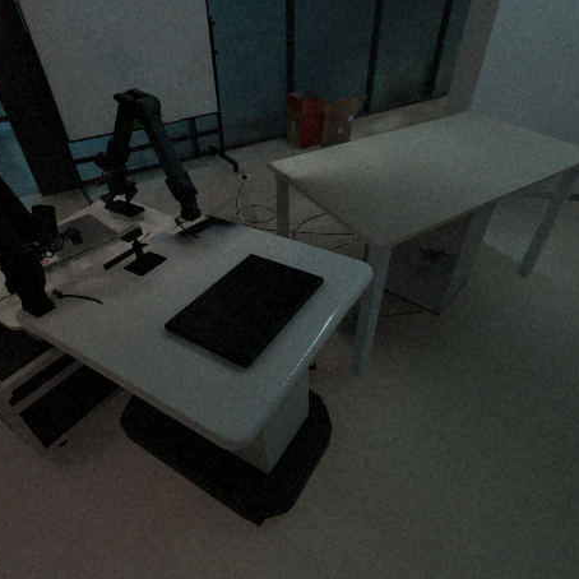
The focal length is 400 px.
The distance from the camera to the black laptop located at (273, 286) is 3.6 ft.
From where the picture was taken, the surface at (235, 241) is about 4.4 ft away.
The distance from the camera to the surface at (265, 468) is 4.3 ft.
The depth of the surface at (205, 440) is 4.7 ft.
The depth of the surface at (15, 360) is 4.2 ft.
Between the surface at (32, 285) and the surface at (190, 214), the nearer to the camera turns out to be the surface at (32, 285).
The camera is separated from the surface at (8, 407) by 4.0 ft.
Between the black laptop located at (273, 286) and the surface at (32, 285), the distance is 2.1 ft.
